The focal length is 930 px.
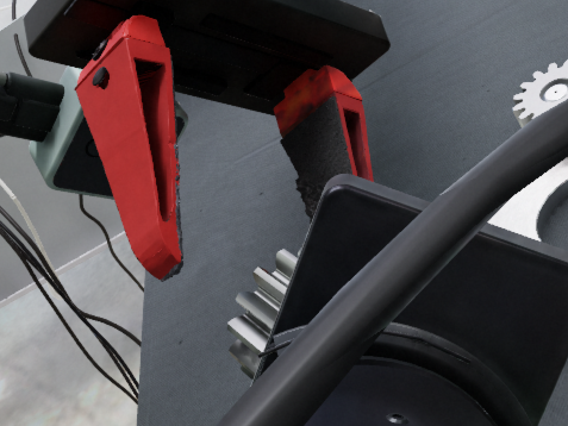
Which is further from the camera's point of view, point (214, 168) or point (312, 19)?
point (214, 168)

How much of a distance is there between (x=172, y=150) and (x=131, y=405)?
5.964 ft

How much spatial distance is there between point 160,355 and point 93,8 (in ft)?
0.92

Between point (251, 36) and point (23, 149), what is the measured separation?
1309mm

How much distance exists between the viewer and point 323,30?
0.964 feet

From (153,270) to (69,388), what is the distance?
200.8 centimetres

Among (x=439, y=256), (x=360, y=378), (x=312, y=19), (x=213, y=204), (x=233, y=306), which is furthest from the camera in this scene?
(x=213, y=204)

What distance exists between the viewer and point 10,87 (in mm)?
309

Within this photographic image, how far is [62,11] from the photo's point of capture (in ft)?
0.85

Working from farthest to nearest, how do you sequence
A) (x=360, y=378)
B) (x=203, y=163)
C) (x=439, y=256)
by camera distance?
(x=203, y=163) > (x=360, y=378) > (x=439, y=256)

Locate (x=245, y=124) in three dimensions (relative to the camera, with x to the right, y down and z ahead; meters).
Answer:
(-0.026, -0.060, 0.628)

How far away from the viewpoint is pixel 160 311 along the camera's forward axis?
20.96 inches

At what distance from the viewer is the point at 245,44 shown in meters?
0.29

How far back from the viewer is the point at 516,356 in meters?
0.16

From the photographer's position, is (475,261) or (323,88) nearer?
(475,261)

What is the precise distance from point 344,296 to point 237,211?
18.94 inches

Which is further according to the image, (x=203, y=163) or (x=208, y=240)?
(x=203, y=163)

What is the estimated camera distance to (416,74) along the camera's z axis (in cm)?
55.6

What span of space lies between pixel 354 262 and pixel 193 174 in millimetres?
464

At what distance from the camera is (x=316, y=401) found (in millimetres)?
75

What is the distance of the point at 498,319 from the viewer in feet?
0.54

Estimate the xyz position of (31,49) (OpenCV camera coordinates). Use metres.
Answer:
(-0.073, -0.047, 0.270)

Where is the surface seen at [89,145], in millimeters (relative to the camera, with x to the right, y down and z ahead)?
(-67, -23, 321)
